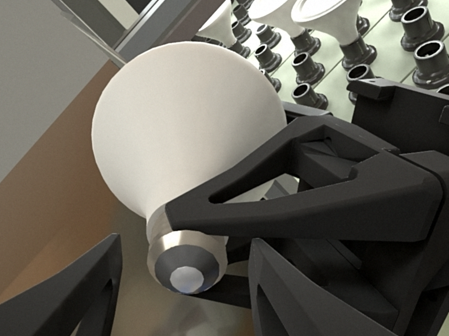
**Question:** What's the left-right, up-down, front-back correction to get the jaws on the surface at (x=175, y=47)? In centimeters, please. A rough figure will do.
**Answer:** 1 centimetre to the left; 5 centimetres up; 10 centimetres forward

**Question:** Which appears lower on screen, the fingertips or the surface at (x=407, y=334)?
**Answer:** The surface at (x=407, y=334)

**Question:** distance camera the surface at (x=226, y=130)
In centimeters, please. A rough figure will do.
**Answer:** About 16 centimetres

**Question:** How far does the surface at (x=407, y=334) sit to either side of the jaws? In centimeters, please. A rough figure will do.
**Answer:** 9 centimetres to the right

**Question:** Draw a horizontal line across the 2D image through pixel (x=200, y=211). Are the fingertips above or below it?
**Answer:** Below

